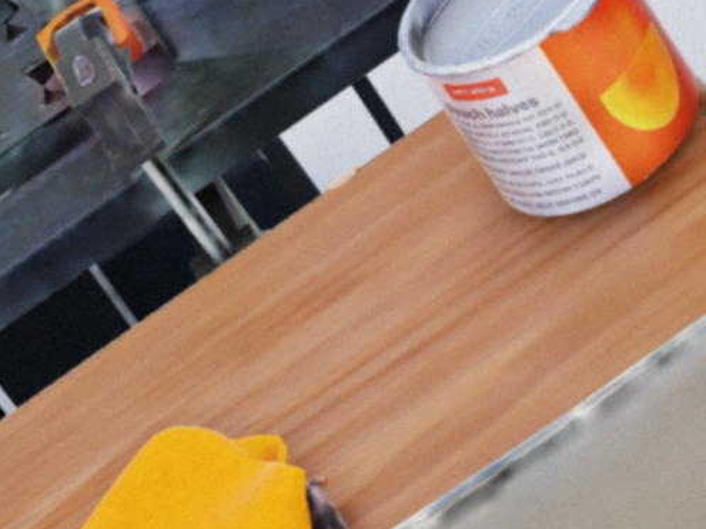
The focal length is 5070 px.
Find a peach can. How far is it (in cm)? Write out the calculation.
Position in the image: (594, 147)
Edge pixels: (479, 162), (667, 34)
Apparent size = √((667 − 479)² + (162 − 34)²) = 227 px
True size ≈ 6.2 cm
Distance from the camera = focal length × true size / apparent size = 5070 × 6.2 / 227 = 138.5 cm
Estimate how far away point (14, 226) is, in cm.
156.2
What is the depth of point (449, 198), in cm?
143.4
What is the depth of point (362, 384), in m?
1.39
